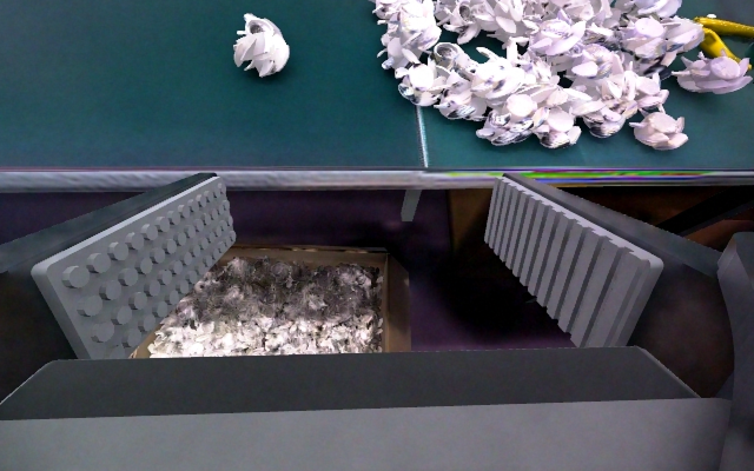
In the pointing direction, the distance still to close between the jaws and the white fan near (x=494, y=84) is 18 cm.
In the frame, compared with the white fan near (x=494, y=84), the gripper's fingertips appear lower.
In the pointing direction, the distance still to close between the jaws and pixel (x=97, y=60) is 27 cm.
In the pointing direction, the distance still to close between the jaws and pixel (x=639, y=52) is 24 cm.
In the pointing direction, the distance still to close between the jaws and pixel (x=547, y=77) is 22 cm.
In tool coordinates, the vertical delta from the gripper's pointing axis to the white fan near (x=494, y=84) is 5 cm up.
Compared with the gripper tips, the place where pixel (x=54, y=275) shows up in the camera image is lower.
